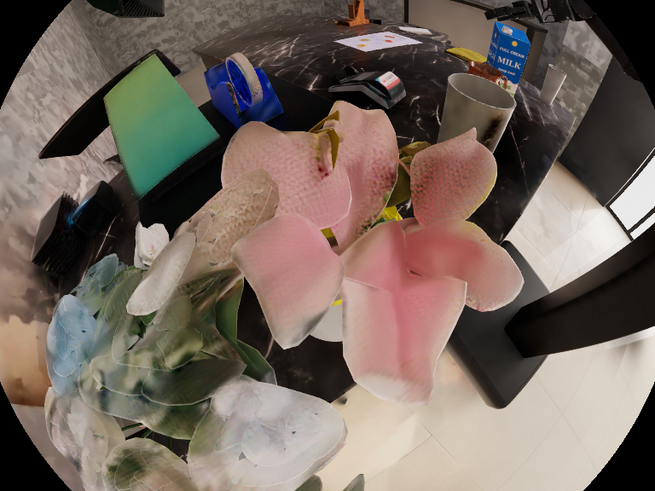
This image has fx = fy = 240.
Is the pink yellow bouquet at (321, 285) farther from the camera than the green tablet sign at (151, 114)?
no
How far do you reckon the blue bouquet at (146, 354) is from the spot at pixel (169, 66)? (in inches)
They're about 16.1 in apart.
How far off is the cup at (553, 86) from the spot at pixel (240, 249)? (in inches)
It comes to 36.4 in.
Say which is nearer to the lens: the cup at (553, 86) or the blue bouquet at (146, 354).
Looks like the blue bouquet.
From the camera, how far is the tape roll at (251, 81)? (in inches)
Approximately 9.8 in.
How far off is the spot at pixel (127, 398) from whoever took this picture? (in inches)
Close to 3.1 in.
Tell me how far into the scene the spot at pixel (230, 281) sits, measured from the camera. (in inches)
It's about 4.3 in away.
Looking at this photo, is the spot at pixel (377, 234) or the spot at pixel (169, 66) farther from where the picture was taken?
The spot at pixel (169, 66).
